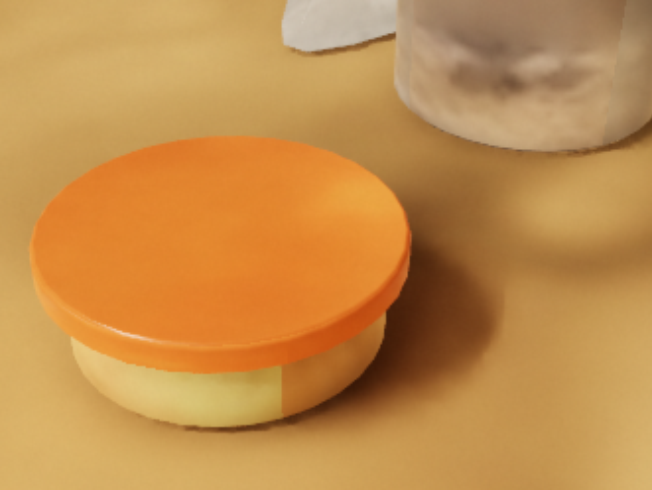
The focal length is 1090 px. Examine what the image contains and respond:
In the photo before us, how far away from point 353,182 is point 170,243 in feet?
0.147

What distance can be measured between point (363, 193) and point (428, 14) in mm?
84

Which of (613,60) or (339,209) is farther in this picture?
(613,60)

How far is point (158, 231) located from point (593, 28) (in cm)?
13.3

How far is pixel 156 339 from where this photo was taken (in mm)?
205

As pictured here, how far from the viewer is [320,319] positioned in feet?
0.685

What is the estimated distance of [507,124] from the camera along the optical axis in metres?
0.309

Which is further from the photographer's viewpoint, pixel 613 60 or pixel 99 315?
pixel 613 60

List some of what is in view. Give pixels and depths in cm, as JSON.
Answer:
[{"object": "orange lidded container", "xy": [178, 250], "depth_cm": 22.8}]

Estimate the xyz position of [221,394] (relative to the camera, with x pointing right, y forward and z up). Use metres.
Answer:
(-0.020, 0.217, -0.029)

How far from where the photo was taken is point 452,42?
0.305m

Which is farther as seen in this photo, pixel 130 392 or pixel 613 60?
pixel 613 60

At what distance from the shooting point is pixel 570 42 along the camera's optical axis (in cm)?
29.2

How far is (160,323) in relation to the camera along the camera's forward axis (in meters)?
0.208

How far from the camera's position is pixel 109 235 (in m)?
0.232

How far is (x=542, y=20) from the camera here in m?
0.289

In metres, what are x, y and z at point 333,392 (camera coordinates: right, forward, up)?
(0.002, 0.228, -0.031)

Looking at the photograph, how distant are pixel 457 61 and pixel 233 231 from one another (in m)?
0.104
